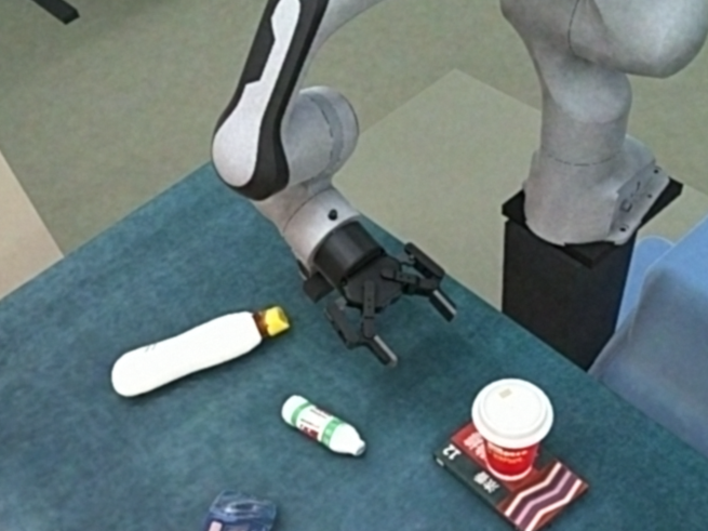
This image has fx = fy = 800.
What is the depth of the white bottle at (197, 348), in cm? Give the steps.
Real size ≈ 23.1 cm
Opposite edges: (112, 381), (266, 322)
Size in pixels = √((266 − 112)² + (381 − 322)²) = 165 px
Distance from the camera = focal length × real size ÷ size in pixels = 800 × 23.1 ÷ 165 = 112.0 cm
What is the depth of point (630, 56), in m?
0.893
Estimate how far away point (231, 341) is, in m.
1.126
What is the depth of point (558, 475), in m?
0.961
